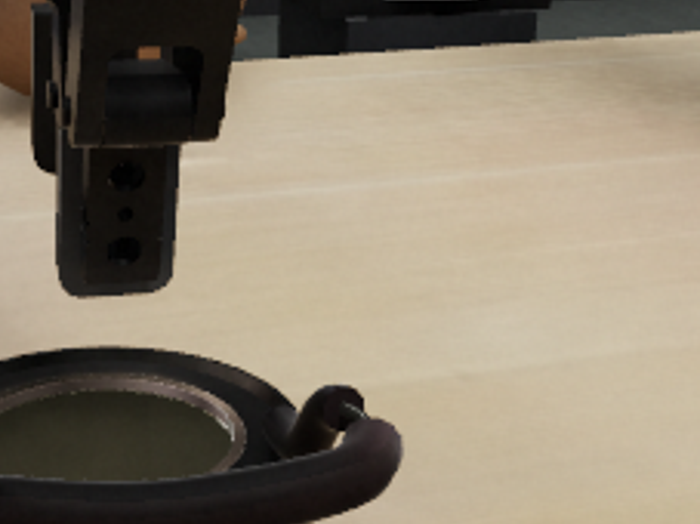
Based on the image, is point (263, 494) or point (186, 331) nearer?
point (263, 494)

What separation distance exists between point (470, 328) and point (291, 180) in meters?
0.172

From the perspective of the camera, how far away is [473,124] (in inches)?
29.93

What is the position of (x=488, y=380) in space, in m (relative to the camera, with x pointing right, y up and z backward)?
(0.042, -0.036, -0.472)

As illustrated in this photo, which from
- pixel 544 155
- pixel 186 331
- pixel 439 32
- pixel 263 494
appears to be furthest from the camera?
pixel 439 32

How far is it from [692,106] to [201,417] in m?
0.527

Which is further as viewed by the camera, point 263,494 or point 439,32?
point 439,32

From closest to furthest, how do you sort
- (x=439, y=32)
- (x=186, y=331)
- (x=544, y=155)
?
(x=186, y=331), (x=544, y=155), (x=439, y=32)

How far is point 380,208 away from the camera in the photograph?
628mm

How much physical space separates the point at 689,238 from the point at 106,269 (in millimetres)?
371

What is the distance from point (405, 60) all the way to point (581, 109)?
0.136m

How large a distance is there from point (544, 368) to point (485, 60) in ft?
1.466

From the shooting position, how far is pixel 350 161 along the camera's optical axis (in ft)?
2.265

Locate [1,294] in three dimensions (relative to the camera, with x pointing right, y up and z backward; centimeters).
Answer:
(-11.9, -1.1, -52.0)

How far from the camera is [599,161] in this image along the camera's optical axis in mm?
706

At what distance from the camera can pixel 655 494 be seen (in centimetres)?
41.0

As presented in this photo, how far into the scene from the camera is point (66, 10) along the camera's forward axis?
25.4 centimetres

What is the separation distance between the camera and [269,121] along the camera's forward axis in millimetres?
752

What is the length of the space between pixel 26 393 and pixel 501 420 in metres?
0.167

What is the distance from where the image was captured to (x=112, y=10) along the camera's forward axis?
0.224 metres

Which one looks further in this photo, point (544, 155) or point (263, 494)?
point (544, 155)

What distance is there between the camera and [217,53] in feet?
0.774

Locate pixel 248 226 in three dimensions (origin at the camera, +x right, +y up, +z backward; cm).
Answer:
(-4.0, 1.4, -59.9)
